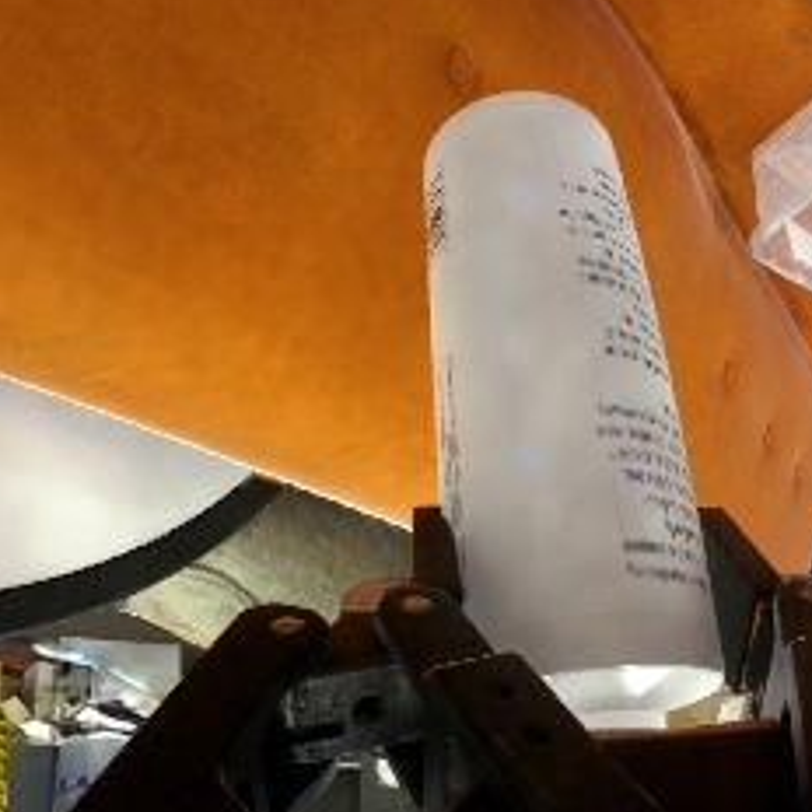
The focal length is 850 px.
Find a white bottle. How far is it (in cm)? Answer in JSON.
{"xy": [582, 334], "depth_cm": 15.4}
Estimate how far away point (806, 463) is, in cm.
119.7
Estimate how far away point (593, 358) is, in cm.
15.1
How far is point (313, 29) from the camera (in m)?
0.414
